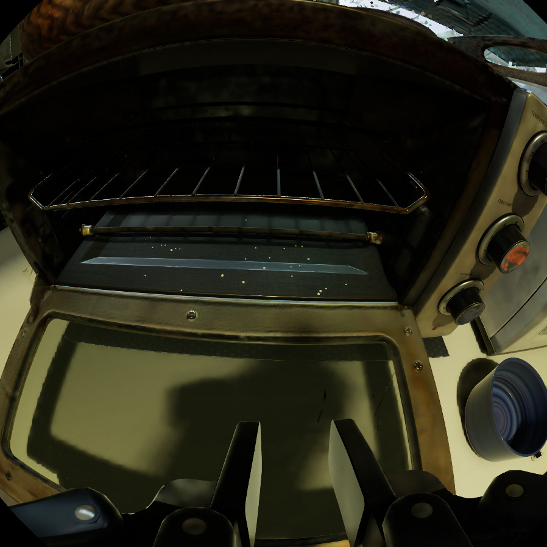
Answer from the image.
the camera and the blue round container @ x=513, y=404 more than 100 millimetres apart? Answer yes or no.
Yes
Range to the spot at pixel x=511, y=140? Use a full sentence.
The estimated depth of the spot at pixel x=511, y=140 from the camera is 74 millimetres.
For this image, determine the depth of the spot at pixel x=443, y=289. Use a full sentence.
The spot at pixel x=443, y=289 appears at a camera distance of 154 millimetres.
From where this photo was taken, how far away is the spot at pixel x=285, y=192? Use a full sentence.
In camera coordinates, the spot at pixel x=285, y=192 has a depth of 317 millimetres.
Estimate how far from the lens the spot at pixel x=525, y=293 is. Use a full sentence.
The spot at pixel x=525, y=293 appears at a camera distance of 160 millimetres.
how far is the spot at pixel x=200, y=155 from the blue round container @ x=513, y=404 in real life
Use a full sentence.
Measured point to point, the blue round container @ x=513, y=404 and the spot at pixel x=200, y=155 are 559 millimetres apart.
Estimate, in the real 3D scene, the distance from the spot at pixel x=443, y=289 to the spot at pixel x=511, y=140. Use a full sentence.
A string stretched from the spot at pixel x=443, y=289 to the spot at pixel x=511, y=140 would measure 115 millimetres.
